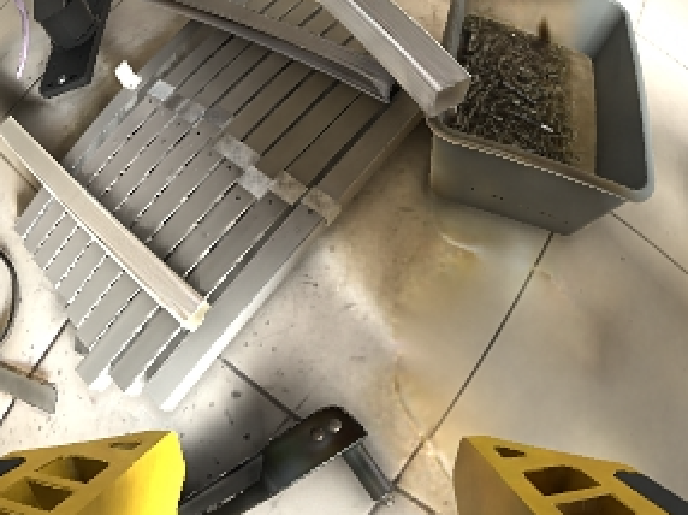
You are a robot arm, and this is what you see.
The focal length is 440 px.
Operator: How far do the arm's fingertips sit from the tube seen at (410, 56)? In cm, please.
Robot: 19.5cm
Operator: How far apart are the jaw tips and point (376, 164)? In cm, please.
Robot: 30.6cm
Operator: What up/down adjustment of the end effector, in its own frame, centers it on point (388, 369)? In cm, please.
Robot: 11.5cm down
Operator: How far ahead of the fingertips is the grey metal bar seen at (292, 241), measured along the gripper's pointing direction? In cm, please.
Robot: 25.0cm
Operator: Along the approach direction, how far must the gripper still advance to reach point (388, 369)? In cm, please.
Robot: 20.5cm
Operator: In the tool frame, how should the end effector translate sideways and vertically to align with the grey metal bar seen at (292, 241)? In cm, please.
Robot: 2.6cm to the left, then 3.1cm down
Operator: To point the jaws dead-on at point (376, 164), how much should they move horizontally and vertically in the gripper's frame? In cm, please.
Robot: 4.1cm to the right, then 2.1cm up
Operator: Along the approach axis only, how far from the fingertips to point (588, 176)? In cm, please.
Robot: 18.6cm
